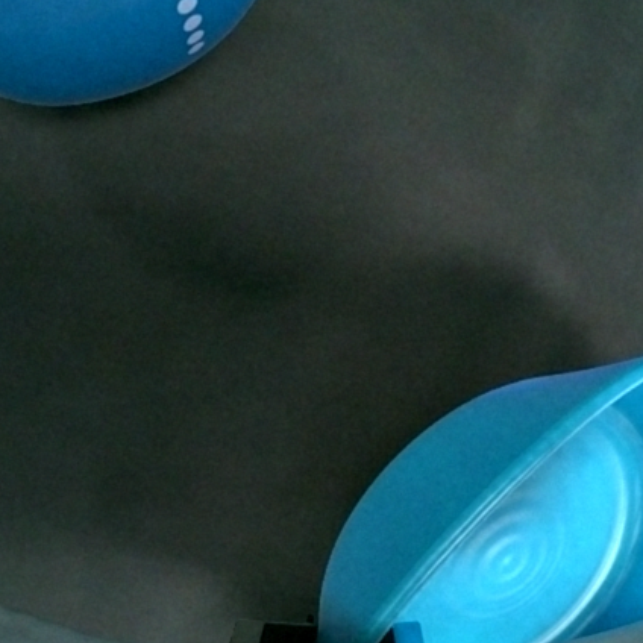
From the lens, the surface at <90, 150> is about 82 mm away.
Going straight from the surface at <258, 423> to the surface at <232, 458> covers 10 mm.
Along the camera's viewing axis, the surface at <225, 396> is 91 mm out.
